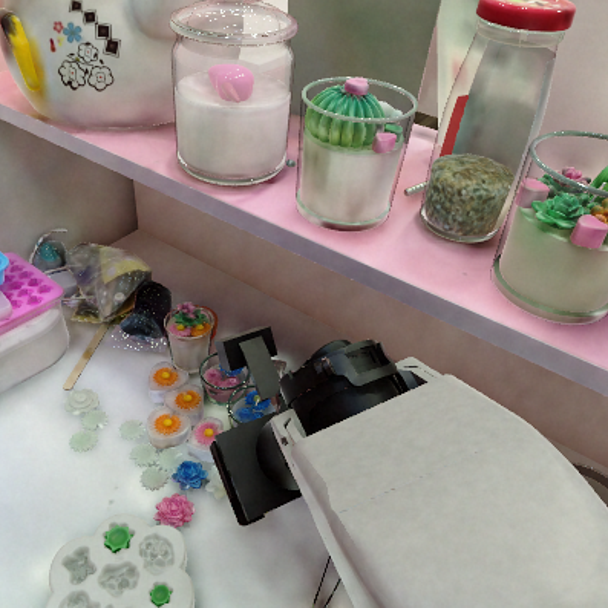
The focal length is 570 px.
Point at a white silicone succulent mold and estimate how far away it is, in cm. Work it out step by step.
Position in the image: (115, 575)
Opposite edges: (52, 560), (186, 560)
Size in pixels = 186 - 52 = 134 px
Actual size: about 11.2 cm
Distance from the camera = focal length * actual size / size in pixels = 570 * 11.2 / 134 = 47.6 cm
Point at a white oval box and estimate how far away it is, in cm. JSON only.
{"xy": [2, 372], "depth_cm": 62.5}
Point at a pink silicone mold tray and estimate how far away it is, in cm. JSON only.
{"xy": [43, 291], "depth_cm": 66.2}
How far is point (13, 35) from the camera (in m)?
0.491
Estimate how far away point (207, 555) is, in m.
0.513
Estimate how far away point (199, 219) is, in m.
0.810
